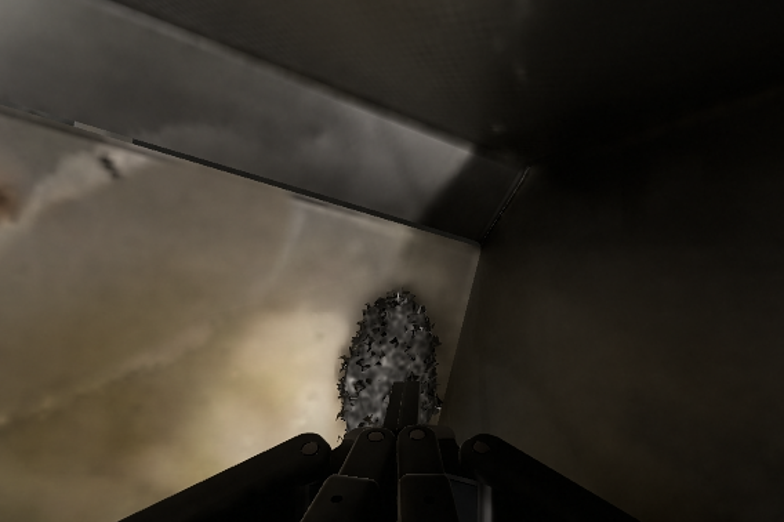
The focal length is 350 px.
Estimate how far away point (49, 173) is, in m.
0.15
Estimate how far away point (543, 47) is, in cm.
10.7
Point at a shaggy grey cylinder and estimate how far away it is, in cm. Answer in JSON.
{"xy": [369, 372], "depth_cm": 18.8}
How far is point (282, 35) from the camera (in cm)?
13.5
